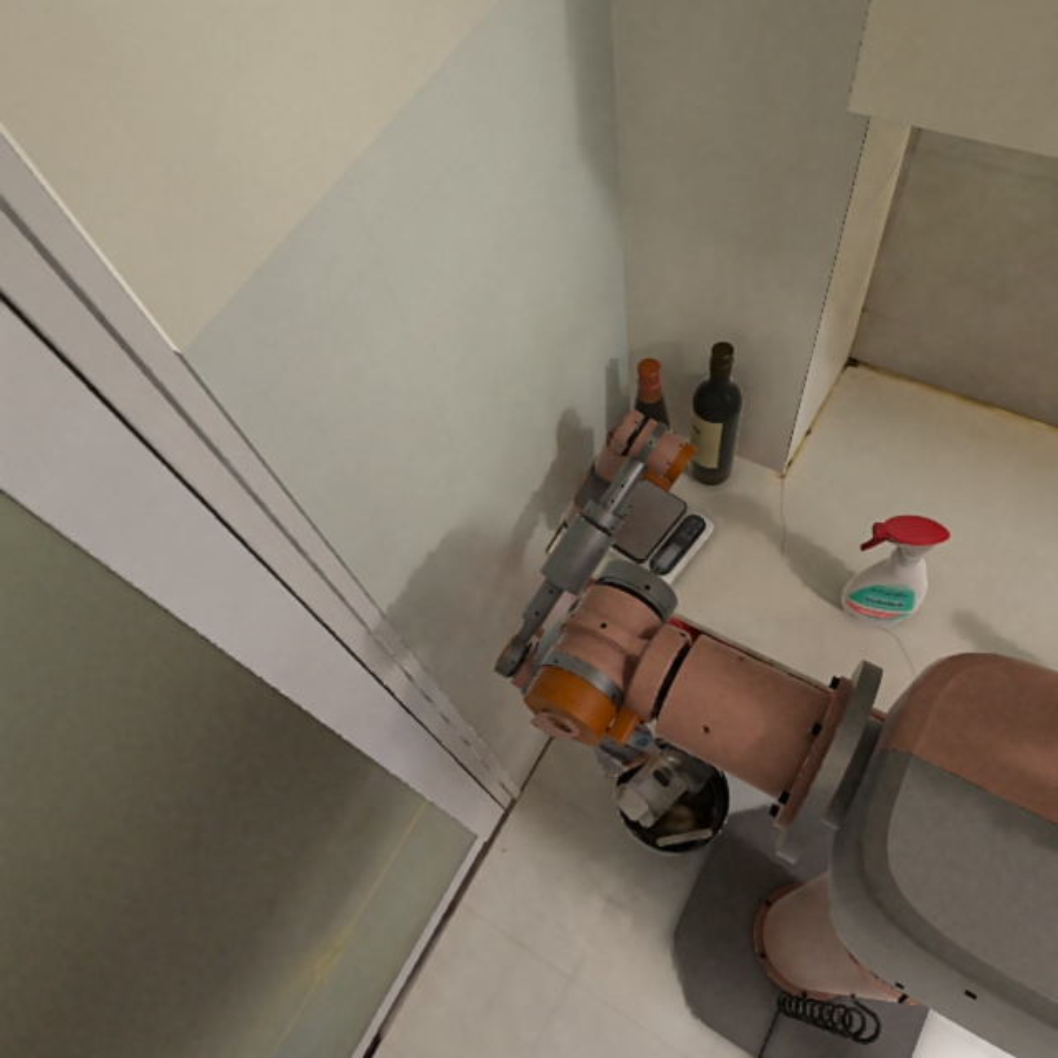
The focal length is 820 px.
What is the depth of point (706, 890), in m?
1.726
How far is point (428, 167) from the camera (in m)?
0.676
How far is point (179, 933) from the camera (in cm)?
84.9
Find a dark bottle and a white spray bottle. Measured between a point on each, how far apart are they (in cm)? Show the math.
Dark bottle: at (718, 440), depth ≈ 121.7 cm
White spray bottle: at (867, 599), depth ≈ 113.9 cm
Gap across the image ≈ 29.5 cm
Depth gap = 121.7 - 113.9 = 7.8 cm
Distance = √(gap across the image² + depth gap²) = √(29.5² + 7.8²) = 30.5 cm
